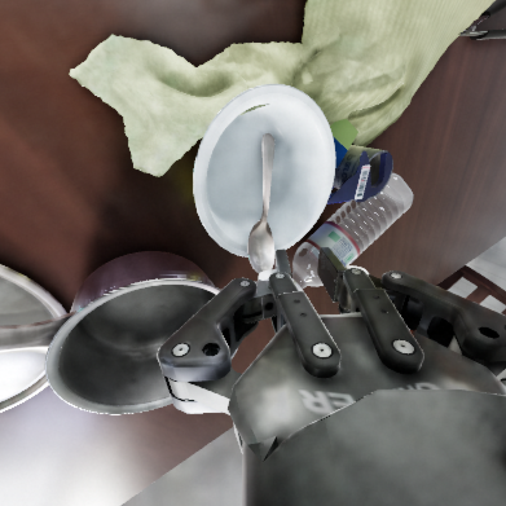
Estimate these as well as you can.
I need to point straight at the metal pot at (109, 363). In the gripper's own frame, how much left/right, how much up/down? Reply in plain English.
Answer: The sideways and vertical offset from the gripper's axis to the metal pot at (109, 363) is 18.5 centimeters to the left and 12.5 centimeters down.
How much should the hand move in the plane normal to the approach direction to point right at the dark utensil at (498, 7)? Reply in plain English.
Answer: In its own frame, the gripper should go toward the dark utensil at (498, 7) by 24.6 centimeters to the right and 20.4 centimeters up.
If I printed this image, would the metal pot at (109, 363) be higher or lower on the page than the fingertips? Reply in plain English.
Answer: The metal pot at (109, 363) is lower in the image.
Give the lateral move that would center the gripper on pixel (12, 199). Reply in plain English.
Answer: The left-right offset of pixel (12, 199) with respect to the end effector is 20.7 centimeters to the left.
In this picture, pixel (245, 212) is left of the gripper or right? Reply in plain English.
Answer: Relative to my fingers, pixel (245, 212) is on my left.
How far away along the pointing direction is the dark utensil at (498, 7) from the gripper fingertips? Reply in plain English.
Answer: Ignoring sideways offset, the dark utensil at (498, 7) is ahead of the fingertips along the approach axis by 21.2 centimeters.
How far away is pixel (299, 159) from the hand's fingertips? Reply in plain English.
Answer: Measured at the fingertips, my distance to pixel (299, 159) is 13.2 centimeters.
